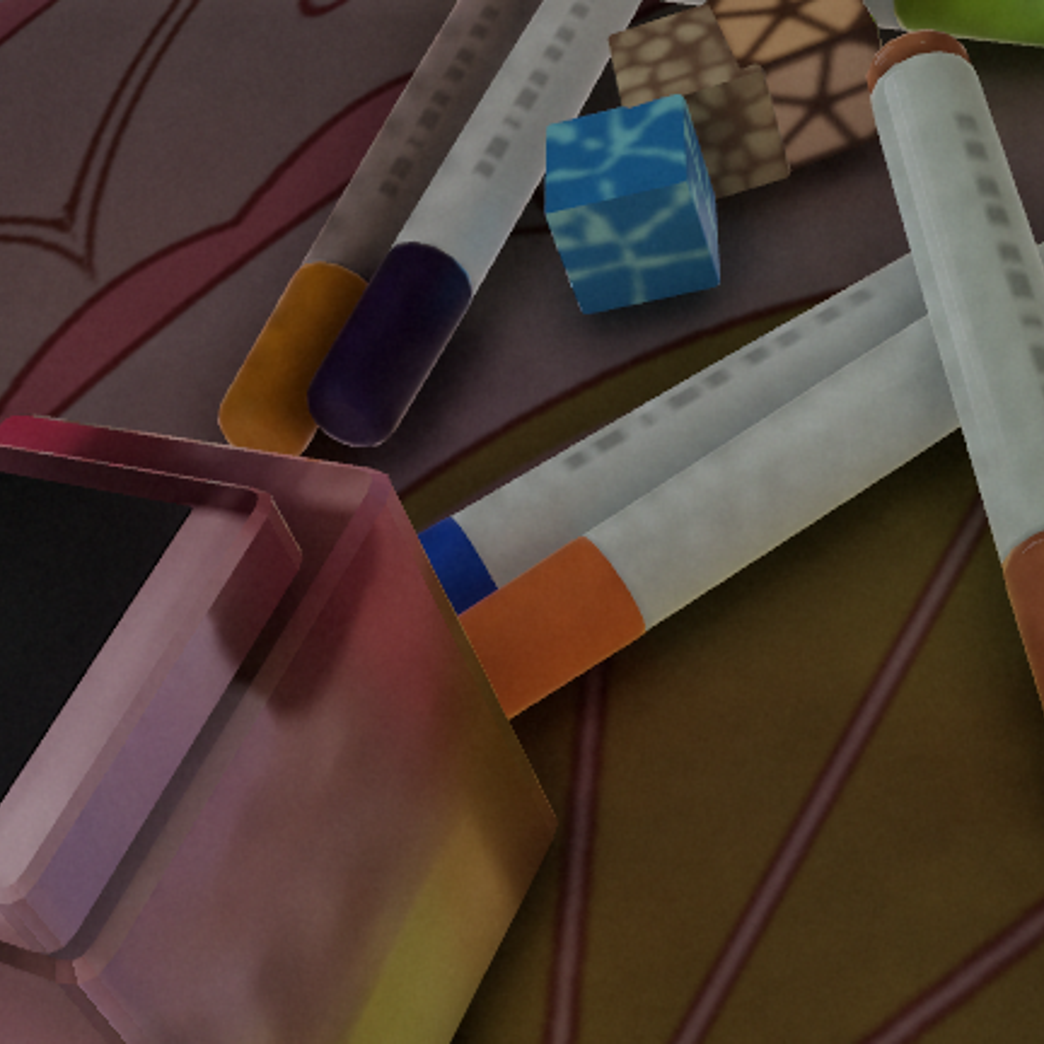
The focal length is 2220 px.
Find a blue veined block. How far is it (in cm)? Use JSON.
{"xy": [646, 196], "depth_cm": 29.9}
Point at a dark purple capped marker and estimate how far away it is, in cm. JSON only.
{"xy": [421, 286], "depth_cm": 31.4}
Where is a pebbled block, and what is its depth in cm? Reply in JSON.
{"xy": [752, 160], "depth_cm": 31.7}
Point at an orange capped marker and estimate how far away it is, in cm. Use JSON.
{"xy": [644, 549], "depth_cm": 26.5}
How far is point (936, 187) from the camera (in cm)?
26.5
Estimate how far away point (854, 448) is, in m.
0.267
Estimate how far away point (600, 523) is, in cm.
27.6
